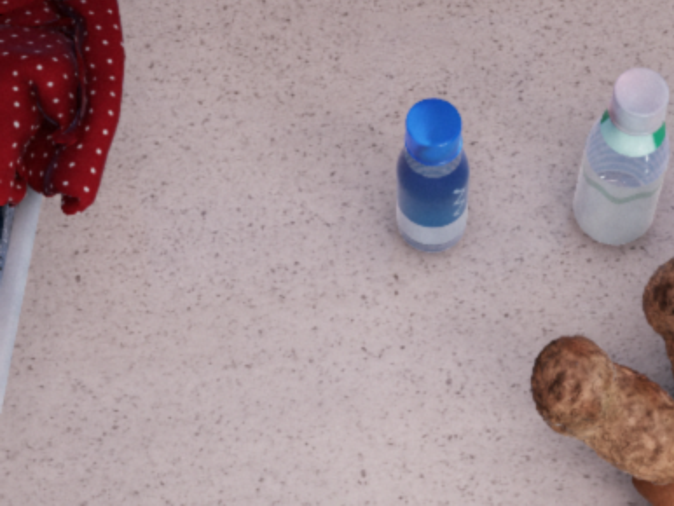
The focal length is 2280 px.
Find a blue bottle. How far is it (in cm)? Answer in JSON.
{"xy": [430, 206], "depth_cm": 149.6}
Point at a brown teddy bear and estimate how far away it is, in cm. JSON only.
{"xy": [582, 393], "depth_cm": 138.5}
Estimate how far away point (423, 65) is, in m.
1.643
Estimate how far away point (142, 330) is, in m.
1.512
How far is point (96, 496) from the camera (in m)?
1.450
